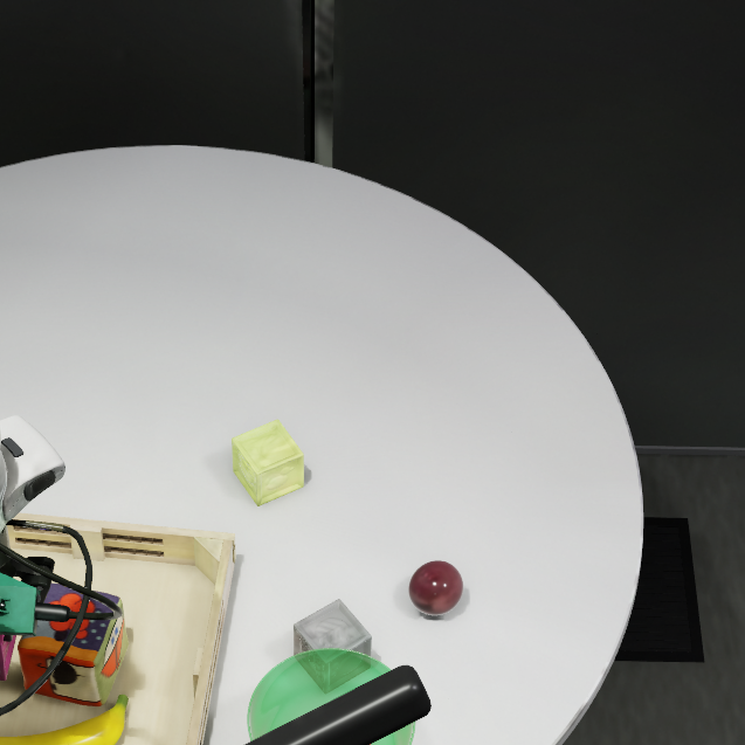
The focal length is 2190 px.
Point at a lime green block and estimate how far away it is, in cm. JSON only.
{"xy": [278, 471], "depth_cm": 220.2}
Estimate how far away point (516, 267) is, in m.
2.454
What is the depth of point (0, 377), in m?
2.312
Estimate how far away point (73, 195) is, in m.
2.490
